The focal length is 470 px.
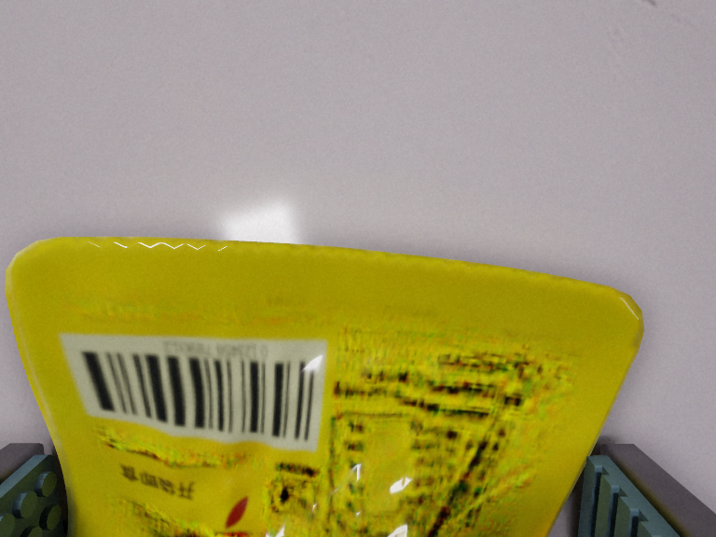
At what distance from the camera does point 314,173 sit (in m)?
0.08

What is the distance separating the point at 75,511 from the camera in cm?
6.8

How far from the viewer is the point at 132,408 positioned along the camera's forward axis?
0.204 ft

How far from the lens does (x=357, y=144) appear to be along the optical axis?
3.27 inches

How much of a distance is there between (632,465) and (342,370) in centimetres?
4.0

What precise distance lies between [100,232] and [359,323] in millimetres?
50

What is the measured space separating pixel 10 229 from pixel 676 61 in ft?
0.40

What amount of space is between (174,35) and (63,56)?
20 millimetres

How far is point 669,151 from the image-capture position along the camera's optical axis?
0.08m

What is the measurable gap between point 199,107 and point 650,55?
0.269ft

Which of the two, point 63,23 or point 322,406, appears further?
point 63,23

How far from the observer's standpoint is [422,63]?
0.280ft

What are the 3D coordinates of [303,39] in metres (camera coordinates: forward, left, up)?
(0.086, 0.010, 0.042)

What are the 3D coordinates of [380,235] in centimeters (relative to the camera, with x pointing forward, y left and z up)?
(8.1, -0.4, 0.6)

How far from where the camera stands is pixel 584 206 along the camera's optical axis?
3.20 inches

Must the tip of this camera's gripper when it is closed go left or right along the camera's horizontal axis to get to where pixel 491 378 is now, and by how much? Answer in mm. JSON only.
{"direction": "right", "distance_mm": 24}

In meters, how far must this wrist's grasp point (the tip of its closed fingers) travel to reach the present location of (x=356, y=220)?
0.04

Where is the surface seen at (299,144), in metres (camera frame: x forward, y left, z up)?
(0.083, 0.010, 0.022)

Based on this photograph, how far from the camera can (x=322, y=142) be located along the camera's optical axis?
0.08 meters

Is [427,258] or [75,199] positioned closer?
[427,258]

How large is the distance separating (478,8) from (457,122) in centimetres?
2.3

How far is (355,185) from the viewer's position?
82 millimetres

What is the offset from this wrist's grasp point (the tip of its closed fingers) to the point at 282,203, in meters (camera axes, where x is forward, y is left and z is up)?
(0.004, 0.008, 0.047)
